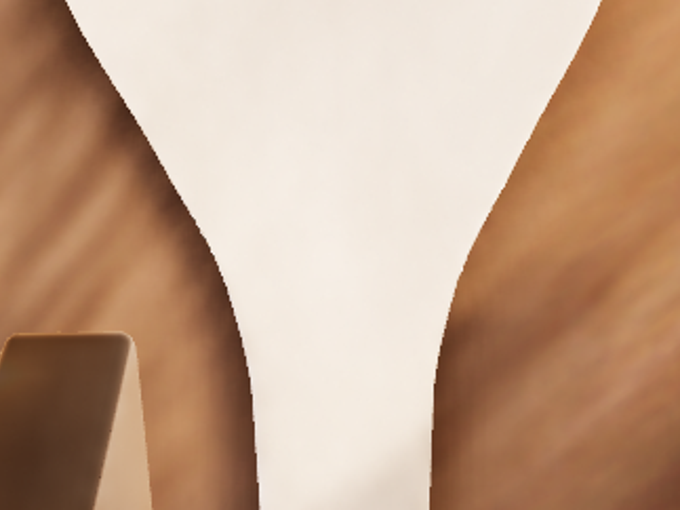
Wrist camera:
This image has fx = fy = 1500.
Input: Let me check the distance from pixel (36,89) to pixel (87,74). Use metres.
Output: 0.004 m
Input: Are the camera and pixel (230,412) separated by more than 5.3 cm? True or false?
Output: true
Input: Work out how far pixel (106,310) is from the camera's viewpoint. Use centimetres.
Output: 11.4 cm
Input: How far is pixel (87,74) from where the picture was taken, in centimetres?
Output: 10.5 cm
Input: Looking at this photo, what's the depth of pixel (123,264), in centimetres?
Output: 11.2 cm
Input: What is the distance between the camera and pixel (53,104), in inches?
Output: 4.2 in
